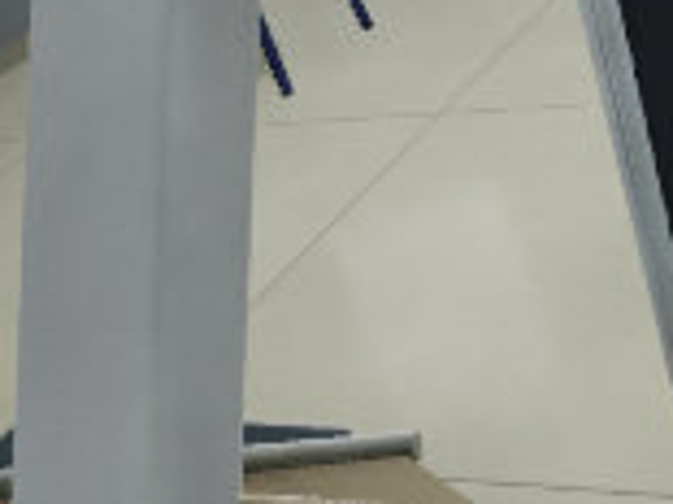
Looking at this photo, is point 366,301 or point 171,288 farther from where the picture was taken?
Point 366,301.
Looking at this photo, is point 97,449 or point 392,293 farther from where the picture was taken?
Point 392,293.
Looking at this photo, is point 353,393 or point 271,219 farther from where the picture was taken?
Point 271,219.
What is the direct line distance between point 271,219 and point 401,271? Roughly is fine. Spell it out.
Thirty-one centimetres.
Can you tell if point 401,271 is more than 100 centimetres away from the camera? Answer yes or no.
Yes.
